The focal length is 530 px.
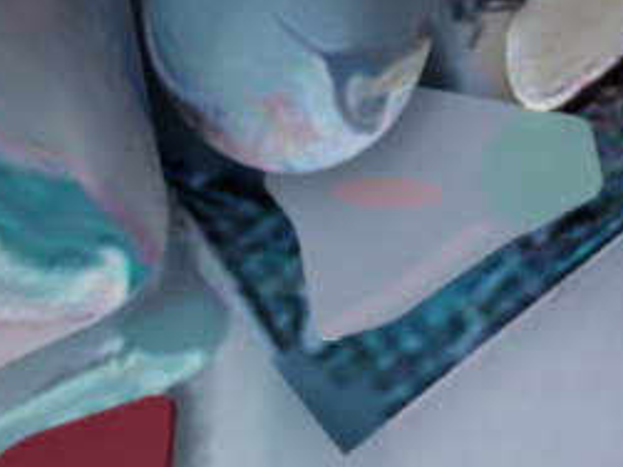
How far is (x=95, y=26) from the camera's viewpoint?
0.077 meters

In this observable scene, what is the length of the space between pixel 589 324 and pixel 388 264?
1.17 inches

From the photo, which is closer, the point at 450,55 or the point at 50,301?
the point at 50,301

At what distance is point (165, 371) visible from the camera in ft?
0.284

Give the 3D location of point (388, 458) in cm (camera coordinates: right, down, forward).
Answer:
(1.1, 3.1, 7.6)

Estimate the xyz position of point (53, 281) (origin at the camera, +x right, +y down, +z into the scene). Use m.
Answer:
(-0.026, 0.005, 0.058)

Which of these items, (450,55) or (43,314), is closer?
(43,314)

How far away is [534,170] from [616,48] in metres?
0.022

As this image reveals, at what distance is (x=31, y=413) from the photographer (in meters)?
0.090

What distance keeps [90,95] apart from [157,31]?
0.019m

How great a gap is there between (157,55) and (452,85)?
0.046 meters

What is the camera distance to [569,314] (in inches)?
2.92

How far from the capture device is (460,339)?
0.073m

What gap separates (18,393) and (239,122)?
0.057 meters

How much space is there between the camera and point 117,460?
8.3cm

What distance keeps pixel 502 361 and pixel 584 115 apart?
0.038m

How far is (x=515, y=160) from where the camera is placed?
7.4cm

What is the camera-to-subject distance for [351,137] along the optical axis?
0.069 meters

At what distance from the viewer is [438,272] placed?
0.241 ft

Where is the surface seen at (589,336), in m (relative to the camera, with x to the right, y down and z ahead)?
(0.039, 0.014, 0.073)
